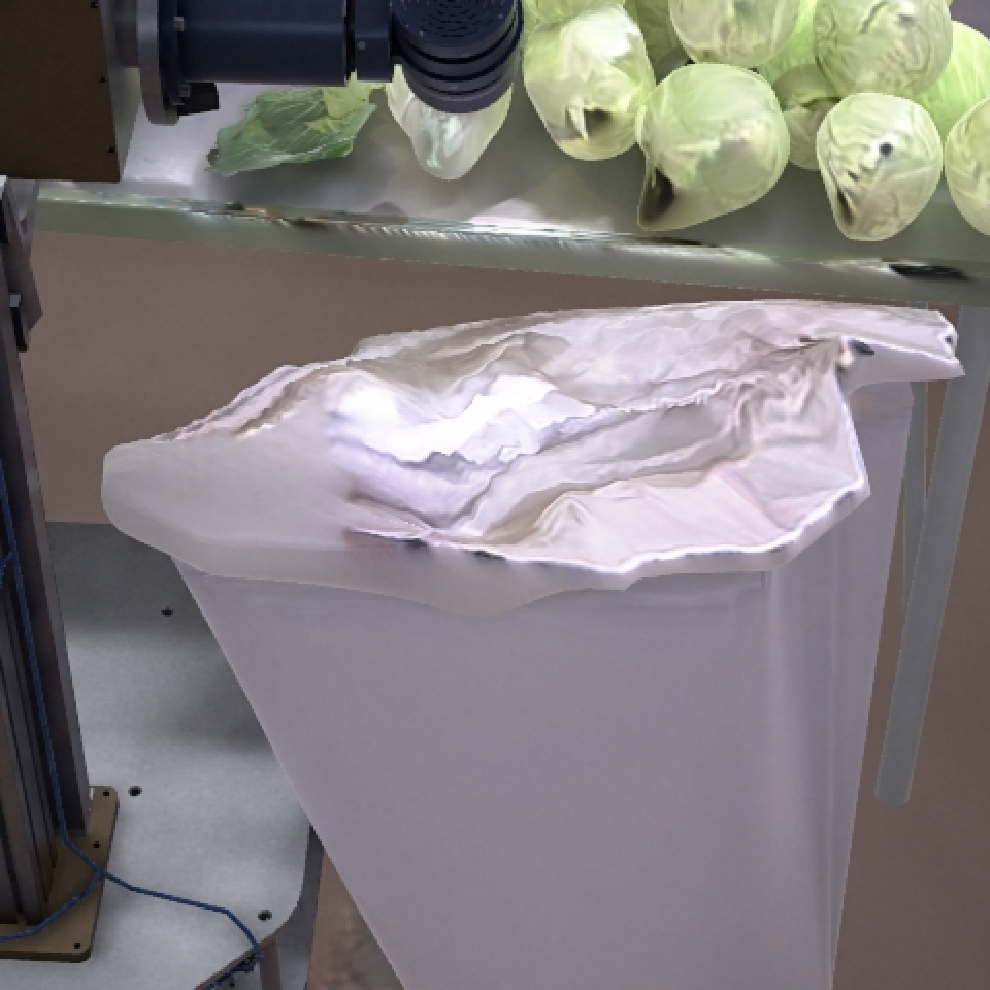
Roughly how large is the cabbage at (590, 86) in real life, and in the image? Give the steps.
Real size ~ 13.4 cm
Edge pixels: (573, 16), (609, 158)
Apparent size = sqrt((609 - 573)**2 + (158 - 16)**2) = 146 px
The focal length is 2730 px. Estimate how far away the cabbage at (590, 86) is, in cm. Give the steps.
Distance = focal length * real size / apparent size = 2730 * 13.4 / 146 = 250.6 cm
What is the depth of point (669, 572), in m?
2.19
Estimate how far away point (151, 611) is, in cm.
275.7
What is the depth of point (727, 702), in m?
2.30
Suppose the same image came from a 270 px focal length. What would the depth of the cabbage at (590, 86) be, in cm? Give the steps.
Distance = focal length * real size / apparent size = 270 * 13.4 / 146 = 24.8 cm
